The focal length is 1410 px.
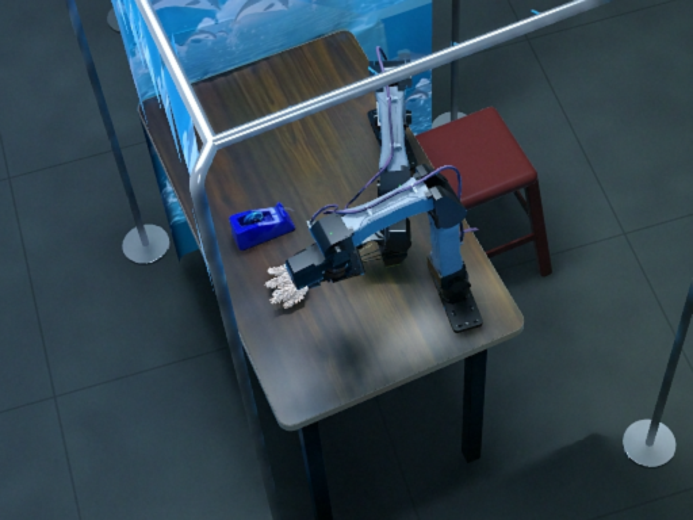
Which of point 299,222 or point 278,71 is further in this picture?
point 278,71

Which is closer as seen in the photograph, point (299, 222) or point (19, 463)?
point (299, 222)

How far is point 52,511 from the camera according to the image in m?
3.762

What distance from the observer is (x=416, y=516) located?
3.699m

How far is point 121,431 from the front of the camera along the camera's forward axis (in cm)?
388.0

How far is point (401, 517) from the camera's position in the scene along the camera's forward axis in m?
3.699

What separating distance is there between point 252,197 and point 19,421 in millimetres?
1056

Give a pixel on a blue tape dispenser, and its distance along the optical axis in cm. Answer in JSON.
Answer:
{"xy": [268, 230], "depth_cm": 327.4}

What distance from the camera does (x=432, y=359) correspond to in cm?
310.9

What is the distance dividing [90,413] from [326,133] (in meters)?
1.089

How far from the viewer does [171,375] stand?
3.966 meters

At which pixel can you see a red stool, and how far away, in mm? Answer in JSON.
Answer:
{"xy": [494, 169], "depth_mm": 3725}

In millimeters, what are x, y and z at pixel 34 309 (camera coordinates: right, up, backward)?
(-910, -144, -4110)

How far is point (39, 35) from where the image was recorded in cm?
469.1

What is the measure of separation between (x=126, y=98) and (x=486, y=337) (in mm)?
1859

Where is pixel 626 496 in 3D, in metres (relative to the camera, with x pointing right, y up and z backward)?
(0.733, -0.620, -3.698)

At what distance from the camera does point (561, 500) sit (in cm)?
370.2

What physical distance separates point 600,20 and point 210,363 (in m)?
1.730

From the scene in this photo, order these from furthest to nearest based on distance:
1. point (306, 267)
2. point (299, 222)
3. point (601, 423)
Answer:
point (601, 423), point (299, 222), point (306, 267)
